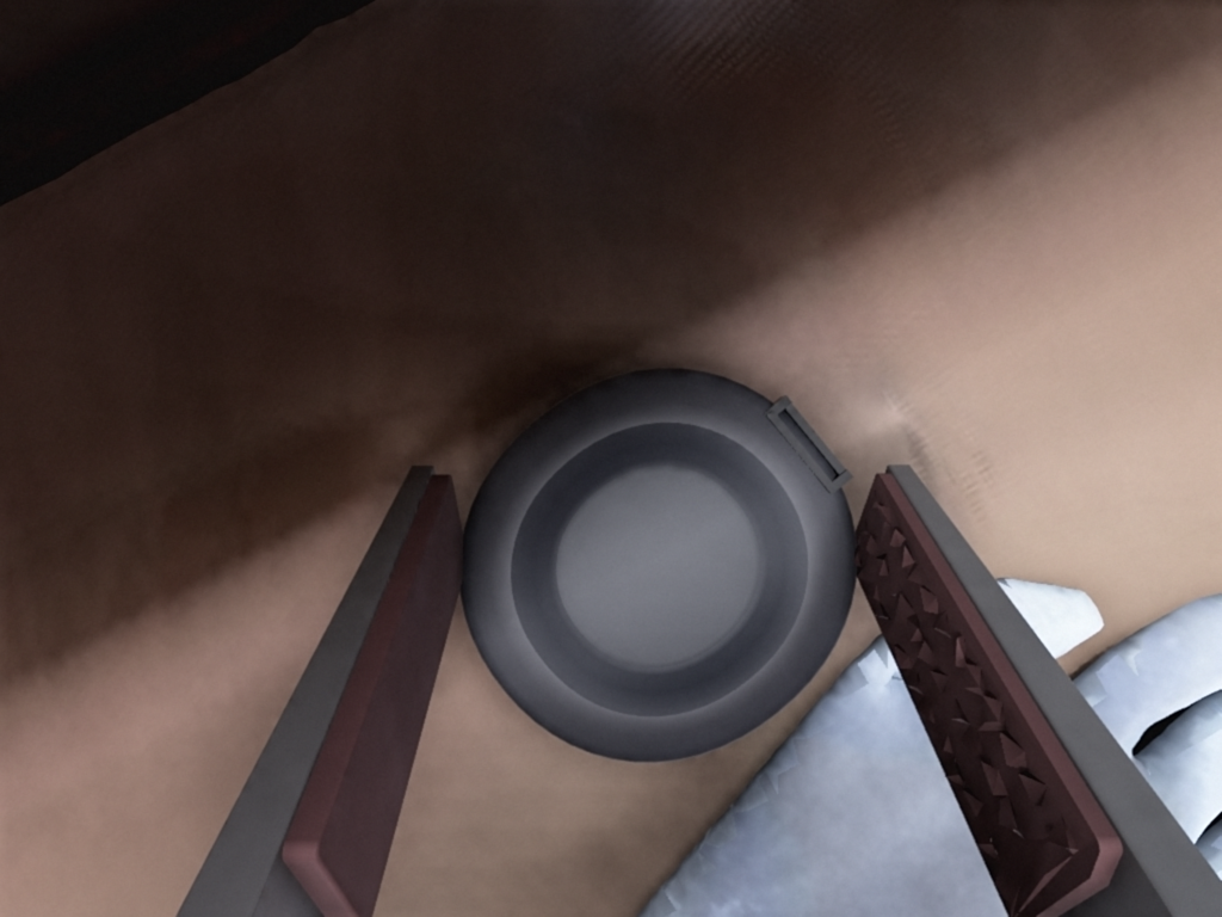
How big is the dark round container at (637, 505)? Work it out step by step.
Physical span ≈ 6.8 cm
Edge pixels: (504, 691), (817, 434)
Span in pixels = √((817 - 504)² + (691 - 434)²) = 405 px
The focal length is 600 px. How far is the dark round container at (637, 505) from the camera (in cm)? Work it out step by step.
Depth = focal length × physical span / span in pixels = 600 × 6.8 / 405 = 10.1 cm
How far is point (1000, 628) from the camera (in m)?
0.069
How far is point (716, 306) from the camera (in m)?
0.120
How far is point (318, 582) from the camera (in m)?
0.119
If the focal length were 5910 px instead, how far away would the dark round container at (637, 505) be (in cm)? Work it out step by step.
Depth = focal length × physical span / span in pixels = 5910 × 6.8 / 405 = 99.2 cm
